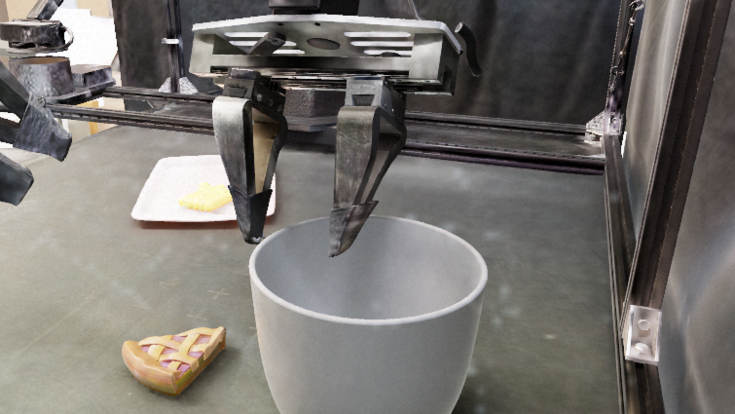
**Question:** The pie slice at pixel (188, 355): less than 83 centimetres from camera? Return a boolean.
**Answer:** True

**Question:** Estimate the camera's range to the yellow toy fries at pixel (202, 199). Give it in centimeters. Roughly is fine.
**Answer:** 69

**Question:** I need to know which is nearer the camera, the round container at pixel (392, 328) or the point at (203, 93).
**Answer:** round container at pixel (392, 328)

**Question:** i need the depth for the point at (382, 123)
Give it in centimeters. Roughly is fine.
**Answer:** 35

**Question:** How far back from the lens is the point at (113, 269)? Give it in centimeters. Roughly is fine.
**Answer:** 57

**Question:** How far are the round container at pixel (392, 328) and the yellow toy fries at pixel (202, 199) from each other? Give it in centimeters. Roughly is fine.
**Answer:** 45

**Question:** Find the depth of the point at (107, 223). Give it in centimeters. Roughly is fine.
**Answer:** 66

**Question:** So how far away from us is the point at (149, 391) in this picture? Give it in centimeters. Roughly is fine.
**Answer:** 41

